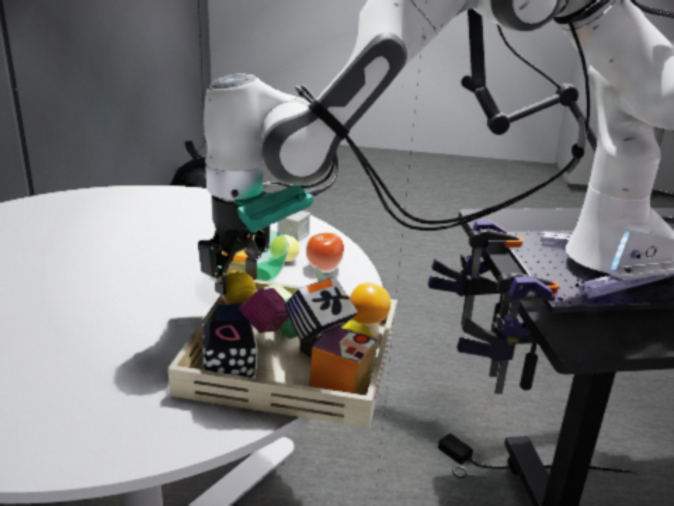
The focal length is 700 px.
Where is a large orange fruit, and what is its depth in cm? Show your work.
Pixel: (372, 311)
Edge pixels: (369, 282), (369, 324)
Apparent size = 324 − 282 = 42 px
Physical size ≈ 7.0 cm
Depth = focal length × physical size ÷ apparent size = 700 × 7.0 ÷ 42 = 116.7 cm
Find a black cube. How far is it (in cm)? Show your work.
Pixel: (238, 349)
Edge pixels: (202, 348), (256, 348)
Apparent size = 256 − 202 = 54 px
Physical size ≈ 7.7 cm
Depth = focal length × physical size ÷ apparent size = 700 × 7.7 ÷ 54 = 99.8 cm
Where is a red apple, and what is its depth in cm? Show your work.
Pixel: (327, 260)
Edge pixels: (306, 252), (343, 252)
Apparent size = 343 − 306 = 37 px
Physical size ≈ 7.3 cm
Depth = focal length × physical size ÷ apparent size = 700 × 7.3 ÷ 37 = 138.1 cm
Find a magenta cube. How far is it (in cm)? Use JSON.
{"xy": [267, 302], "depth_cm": 111.1}
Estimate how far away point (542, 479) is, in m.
1.821
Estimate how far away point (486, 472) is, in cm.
196.0
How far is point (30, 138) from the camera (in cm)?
209.1
